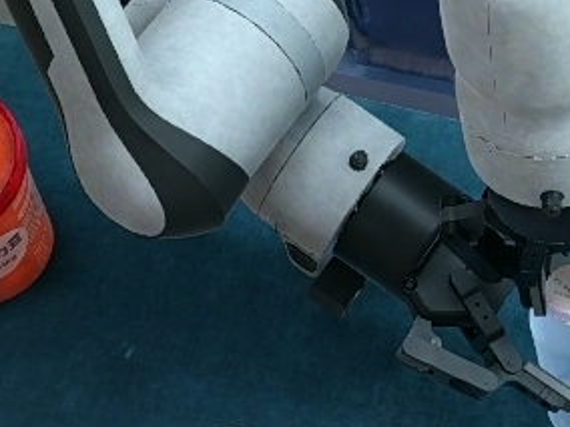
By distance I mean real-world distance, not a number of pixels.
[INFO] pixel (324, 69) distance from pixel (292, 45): 0.1 feet
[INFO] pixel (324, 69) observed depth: 3.8 feet
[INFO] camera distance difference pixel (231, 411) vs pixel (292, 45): 0.7 feet
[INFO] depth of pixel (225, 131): 3.7 feet
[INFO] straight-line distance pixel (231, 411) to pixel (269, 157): 0.7 feet
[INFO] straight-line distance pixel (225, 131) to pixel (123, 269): 1.1 feet
